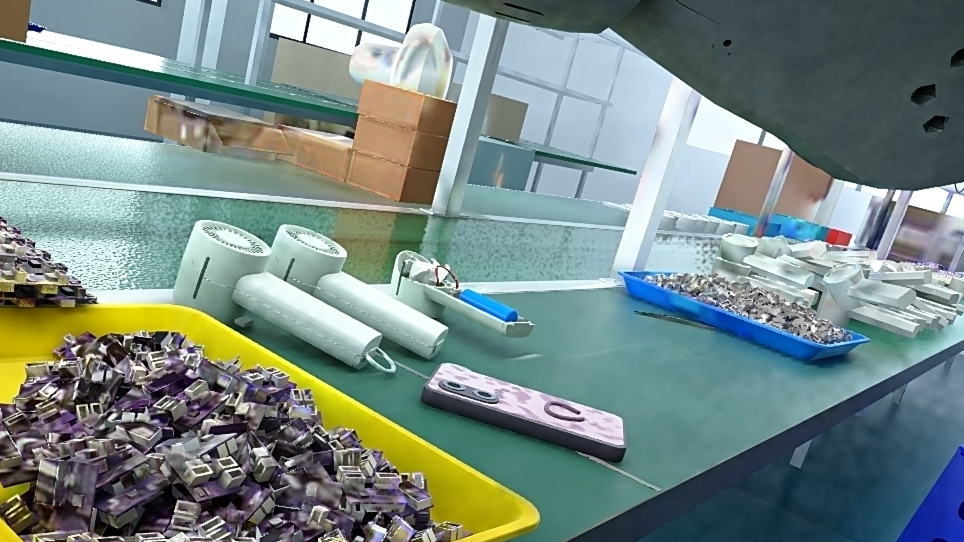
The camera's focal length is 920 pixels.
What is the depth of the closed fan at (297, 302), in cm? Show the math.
Physical size ~ 16.9 cm
Opposite edges: (183, 257), (381, 336)
Size in pixels = sqrt((381 - 183)**2 + (336 - 257)**2) = 213 px
Depth = focal length * physical size / size in pixels = 920 * 16.9 / 213 = 73.0 cm
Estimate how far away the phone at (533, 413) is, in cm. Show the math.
Physical size ~ 15.5 cm
Opposite edges: (427, 381), (625, 442)
Size in pixels = sqrt((625 - 427)**2 + (442 - 381)**2) = 207 px
Depth = focal length * physical size / size in pixels = 920 * 15.5 / 207 = 68.9 cm
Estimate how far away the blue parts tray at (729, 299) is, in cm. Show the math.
Physical size ~ 34.4 cm
Opposite edges: (644, 271), (851, 349)
Size in pixels = sqrt((851 - 644)**2 + (349 - 271)**2) = 221 px
Depth = focal length * physical size / size in pixels = 920 * 34.4 / 221 = 143.2 cm
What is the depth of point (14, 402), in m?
0.47
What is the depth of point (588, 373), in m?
0.90
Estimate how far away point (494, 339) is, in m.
0.93
